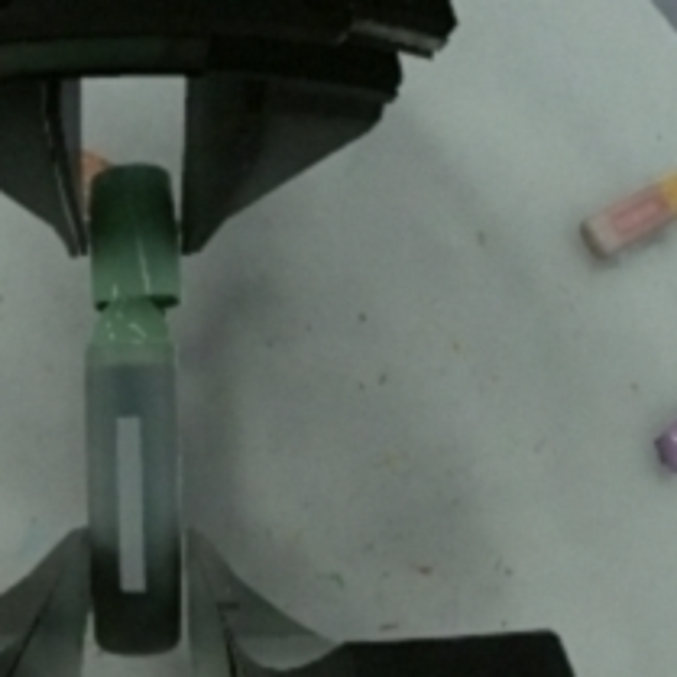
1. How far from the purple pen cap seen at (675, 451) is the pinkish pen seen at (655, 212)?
around 0.128 m
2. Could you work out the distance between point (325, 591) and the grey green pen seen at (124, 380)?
around 0.125 m
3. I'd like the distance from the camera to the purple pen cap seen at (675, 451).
around 0.266 m
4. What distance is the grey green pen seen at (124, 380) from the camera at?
around 0.134 m
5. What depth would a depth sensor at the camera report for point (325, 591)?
around 0.209 m
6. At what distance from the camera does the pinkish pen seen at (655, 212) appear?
around 0.300 m
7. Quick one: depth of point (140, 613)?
around 0.120 m
